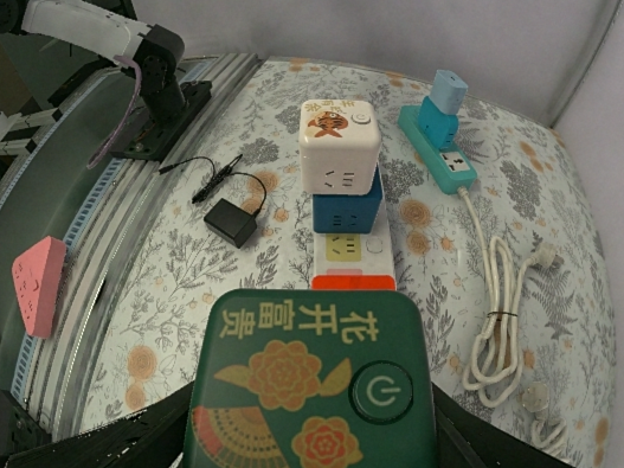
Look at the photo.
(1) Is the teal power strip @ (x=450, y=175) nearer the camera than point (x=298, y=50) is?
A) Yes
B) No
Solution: A
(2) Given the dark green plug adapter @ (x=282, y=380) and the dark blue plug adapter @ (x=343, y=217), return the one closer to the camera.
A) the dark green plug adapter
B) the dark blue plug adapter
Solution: A
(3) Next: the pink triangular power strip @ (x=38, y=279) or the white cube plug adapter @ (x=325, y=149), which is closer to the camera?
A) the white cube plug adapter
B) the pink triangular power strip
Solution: A
